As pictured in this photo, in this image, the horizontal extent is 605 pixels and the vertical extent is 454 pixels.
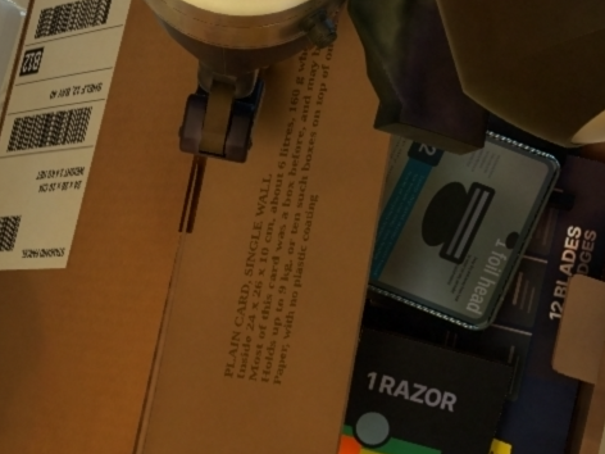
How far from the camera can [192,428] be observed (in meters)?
0.887

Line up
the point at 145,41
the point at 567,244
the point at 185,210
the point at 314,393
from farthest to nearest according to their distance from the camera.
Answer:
the point at 567,244 → the point at 145,41 → the point at 185,210 → the point at 314,393

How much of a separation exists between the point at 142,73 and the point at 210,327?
150mm

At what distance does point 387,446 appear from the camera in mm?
1012

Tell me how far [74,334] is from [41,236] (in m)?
0.070

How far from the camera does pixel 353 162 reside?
87.9 centimetres

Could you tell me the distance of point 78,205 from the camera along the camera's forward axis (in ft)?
3.259

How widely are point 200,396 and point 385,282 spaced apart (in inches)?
6.26

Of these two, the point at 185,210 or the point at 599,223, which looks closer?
the point at 185,210

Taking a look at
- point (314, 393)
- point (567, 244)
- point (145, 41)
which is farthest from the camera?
point (567, 244)

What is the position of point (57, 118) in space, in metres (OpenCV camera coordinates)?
(-0.124, -0.054, 1.035)

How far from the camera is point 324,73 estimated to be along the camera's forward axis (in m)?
0.897

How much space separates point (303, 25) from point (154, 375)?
0.240 meters

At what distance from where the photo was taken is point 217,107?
0.809 m

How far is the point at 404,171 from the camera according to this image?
104.3 centimetres

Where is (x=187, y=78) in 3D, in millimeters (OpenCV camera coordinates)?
(-53, -68, 948)

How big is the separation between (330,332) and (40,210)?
0.719 ft

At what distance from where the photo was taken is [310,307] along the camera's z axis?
34.33 inches

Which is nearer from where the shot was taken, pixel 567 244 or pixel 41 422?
pixel 41 422

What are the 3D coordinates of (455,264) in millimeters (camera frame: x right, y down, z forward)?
(76, 19, 1022)

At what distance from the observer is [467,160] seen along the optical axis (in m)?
1.048

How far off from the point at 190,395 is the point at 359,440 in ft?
0.481
